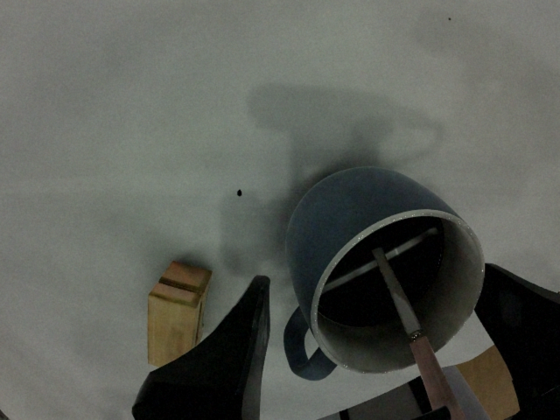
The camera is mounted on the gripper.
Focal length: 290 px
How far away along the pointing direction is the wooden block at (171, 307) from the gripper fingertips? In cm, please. The wooden block at (171, 307) is 2.5 cm ahead.
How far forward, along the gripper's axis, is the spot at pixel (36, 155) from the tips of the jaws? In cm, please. Roughly 7.3 cm.
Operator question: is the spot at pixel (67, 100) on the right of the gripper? no
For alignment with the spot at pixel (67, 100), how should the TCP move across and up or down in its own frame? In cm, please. Move 19.5 cm left and 9.3 cm up.
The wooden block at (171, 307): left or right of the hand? Pretty sure it's left.
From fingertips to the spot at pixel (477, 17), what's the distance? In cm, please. Distance is 20.6 cm.
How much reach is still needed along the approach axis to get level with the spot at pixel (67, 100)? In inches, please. 3.0 in more.
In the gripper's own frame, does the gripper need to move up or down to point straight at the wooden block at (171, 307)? Move down.
